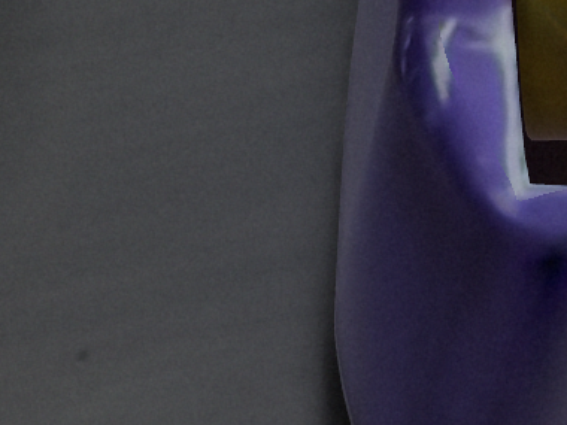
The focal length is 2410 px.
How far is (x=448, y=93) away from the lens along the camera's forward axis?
32.3cm

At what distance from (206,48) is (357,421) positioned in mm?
85

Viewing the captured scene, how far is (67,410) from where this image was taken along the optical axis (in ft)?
1.363

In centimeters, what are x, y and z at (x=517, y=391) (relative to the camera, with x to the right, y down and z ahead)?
(3.4, 2.6, 34.6)

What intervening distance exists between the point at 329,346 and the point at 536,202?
112 mm

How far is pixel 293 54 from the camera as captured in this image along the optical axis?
44.8cm

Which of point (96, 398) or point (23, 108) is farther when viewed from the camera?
point (23, 108)

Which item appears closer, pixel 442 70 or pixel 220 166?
pixel 442 70

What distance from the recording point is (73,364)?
42.0cm

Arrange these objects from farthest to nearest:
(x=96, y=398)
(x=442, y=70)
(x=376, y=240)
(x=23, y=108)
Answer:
(x=23, y=108)
(x=96, y=398)
(x=376, y=240)
(x=442, y=70)

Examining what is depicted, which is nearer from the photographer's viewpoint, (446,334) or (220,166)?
(446,334)

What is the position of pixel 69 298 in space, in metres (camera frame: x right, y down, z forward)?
(-0.038, 0.015, 0.426)

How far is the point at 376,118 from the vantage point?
350 millimetres

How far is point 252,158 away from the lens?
43.8 centimetres

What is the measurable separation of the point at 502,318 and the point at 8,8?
15.9 centimetres

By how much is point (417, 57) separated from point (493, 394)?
0.175 feet

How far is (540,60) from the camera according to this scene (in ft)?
1.137

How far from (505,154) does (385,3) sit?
0.175 ft

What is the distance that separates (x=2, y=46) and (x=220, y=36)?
4.1 centimetres

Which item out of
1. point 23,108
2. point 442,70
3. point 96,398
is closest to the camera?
point 442,70

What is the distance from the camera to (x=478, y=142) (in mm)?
319

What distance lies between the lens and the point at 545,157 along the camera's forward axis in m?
0.414

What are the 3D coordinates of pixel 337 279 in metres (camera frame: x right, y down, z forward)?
(0.009, 0.011, 0.413)
